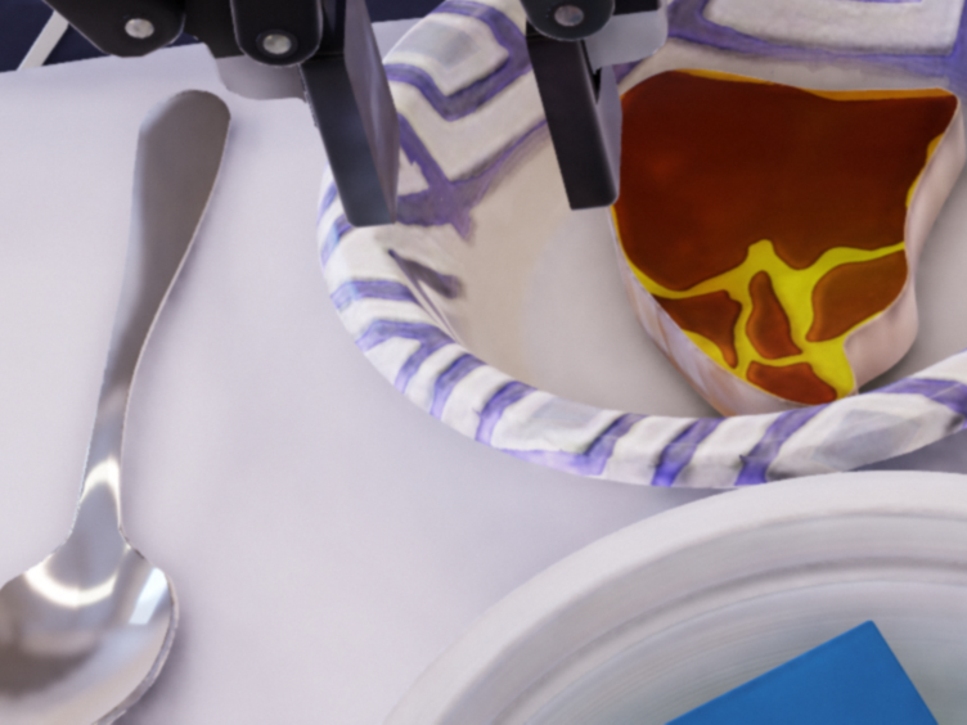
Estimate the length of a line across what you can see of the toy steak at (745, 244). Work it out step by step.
Physical span ≈ 5.4 cm
Edges: (612, 234), (919, 258)
Span in the image = √((919 - 612)² + (258 - 234)²) = 308 px
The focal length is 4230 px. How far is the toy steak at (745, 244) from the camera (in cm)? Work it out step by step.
Distance from the camera = focal length × physical span / span in the image = 4230 × 5.4 / 308 = 74.2 cm
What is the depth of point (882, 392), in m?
0.686
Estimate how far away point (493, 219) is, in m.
0.776
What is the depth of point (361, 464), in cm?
75.4
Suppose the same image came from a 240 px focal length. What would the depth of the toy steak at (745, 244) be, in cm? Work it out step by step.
Distance from the camera = focal length × physical span / span in the image = 240 × 5.4 / 308 = 4.2 cm
